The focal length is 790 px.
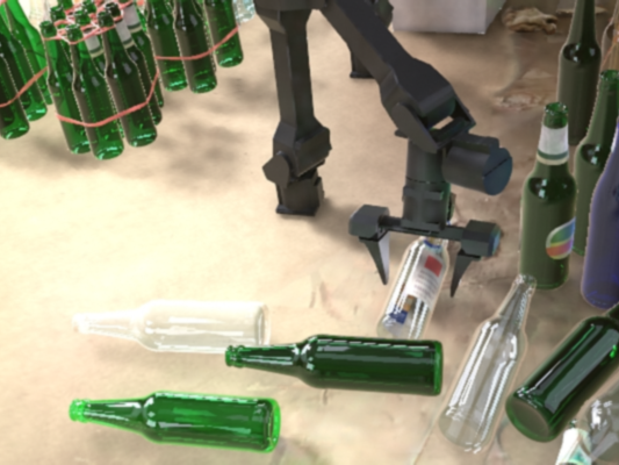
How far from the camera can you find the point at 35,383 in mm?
1033

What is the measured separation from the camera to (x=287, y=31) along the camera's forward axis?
104.7cm

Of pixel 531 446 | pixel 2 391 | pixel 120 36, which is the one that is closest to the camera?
pixel 531 446

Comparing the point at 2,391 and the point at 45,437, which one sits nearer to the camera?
the point at 45,437

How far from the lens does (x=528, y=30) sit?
1.672m

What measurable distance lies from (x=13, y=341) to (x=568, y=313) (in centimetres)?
75.1

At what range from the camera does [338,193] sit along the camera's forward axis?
4.242 feet

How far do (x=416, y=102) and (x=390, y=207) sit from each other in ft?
1.125

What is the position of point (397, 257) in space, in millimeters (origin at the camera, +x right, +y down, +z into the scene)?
(127, 36, 1148)

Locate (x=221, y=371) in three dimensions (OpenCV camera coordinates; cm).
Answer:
(-11.3, 17.7, 101.1)

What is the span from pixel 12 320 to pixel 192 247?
0.928 ft

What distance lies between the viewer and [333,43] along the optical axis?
1749mm

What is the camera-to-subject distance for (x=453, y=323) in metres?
1.030

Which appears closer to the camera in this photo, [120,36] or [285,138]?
[285,138]

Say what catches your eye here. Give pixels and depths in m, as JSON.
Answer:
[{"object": "clear bottle", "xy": [489, 358], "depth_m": 0.892}, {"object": "green bottle", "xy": [177, 417], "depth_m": 0.888}]

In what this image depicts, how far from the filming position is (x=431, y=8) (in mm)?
1694

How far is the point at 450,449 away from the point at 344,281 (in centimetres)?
31.3

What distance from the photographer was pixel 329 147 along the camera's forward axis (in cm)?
119.0
